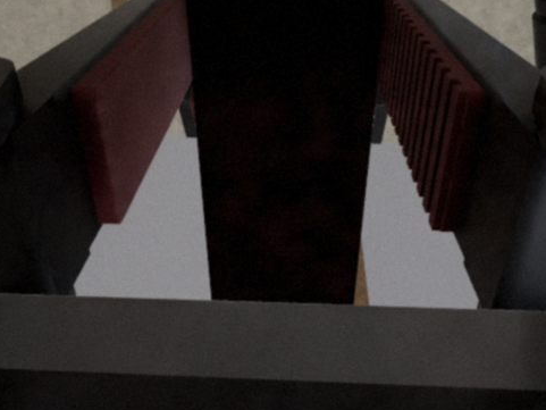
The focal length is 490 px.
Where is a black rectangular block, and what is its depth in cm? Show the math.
Position in the image: (248, 64)
Edge pixels: (196, 134), (372, 134)
Size in pixels = 372 - 196 = 176 px
Physical size ≈ 4.5 cm
Depth = focal length · physical size / size in pixels = 490 · 4.5 / 176 = 12.5 cm
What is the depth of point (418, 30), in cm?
8.2
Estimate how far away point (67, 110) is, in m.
0.060
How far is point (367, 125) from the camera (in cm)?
12.4
